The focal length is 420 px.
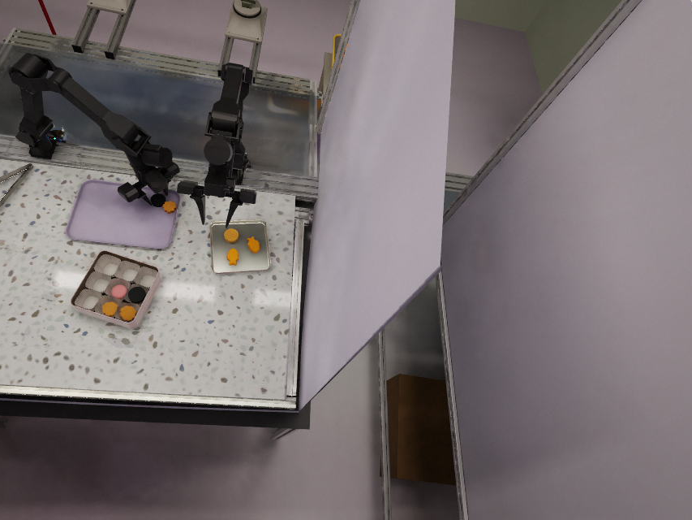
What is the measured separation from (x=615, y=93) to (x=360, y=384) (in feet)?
5.609

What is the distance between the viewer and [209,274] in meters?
1.275

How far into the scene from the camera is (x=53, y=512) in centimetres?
164.7

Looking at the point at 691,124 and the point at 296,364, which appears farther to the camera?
the point at 296,364

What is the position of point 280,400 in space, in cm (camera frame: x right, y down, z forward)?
(-18.8, 39.9, 118.5)

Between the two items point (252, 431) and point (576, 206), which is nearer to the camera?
point (576, 206)

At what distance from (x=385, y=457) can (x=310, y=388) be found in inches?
39.74

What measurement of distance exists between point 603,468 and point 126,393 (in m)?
1.092

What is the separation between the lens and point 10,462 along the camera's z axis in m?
1.677

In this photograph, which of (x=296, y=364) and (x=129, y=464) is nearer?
(x=296, y=364)

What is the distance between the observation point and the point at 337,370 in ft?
2.307

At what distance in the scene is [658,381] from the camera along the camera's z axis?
0.696 m

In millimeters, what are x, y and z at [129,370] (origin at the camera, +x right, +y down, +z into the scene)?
(-587, 299, 1104)

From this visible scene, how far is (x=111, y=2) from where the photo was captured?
1.578 meters

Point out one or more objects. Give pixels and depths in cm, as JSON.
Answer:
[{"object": "purple tray", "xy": [96, 197], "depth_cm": 128.9}, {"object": "silver metal tray", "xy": [255, 226], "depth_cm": 138.2}, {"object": "pink box", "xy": [139, 314], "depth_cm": 113.6}]

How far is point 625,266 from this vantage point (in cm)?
77.8

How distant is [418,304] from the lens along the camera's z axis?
246.7cm

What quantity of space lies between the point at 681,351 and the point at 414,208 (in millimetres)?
522
